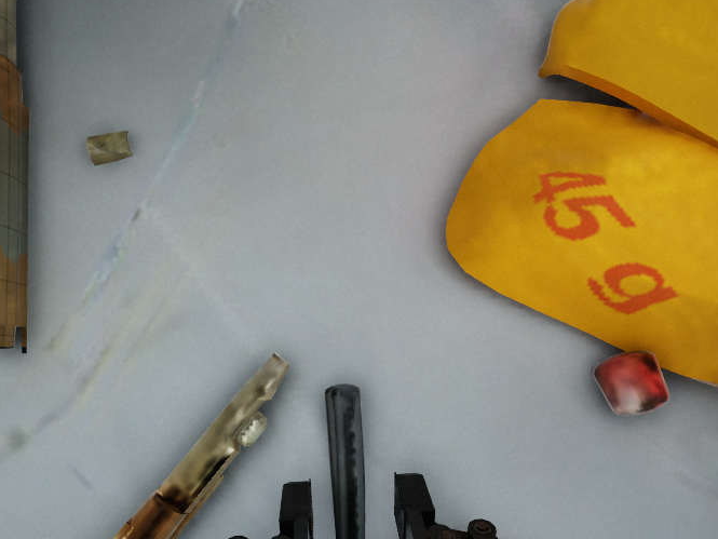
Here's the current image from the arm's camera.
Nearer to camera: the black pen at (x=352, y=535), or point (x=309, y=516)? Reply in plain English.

Point (x=309, y=516).

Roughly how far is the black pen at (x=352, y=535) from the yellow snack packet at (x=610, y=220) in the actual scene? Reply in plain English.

Straight line: 5.5 in.

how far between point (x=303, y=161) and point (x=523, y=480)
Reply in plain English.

I get 5.7 in.

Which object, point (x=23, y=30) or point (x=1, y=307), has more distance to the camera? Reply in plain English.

Point (x=23, y=30) is more distant.

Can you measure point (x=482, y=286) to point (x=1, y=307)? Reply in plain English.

Around 6.8 in, point to point.

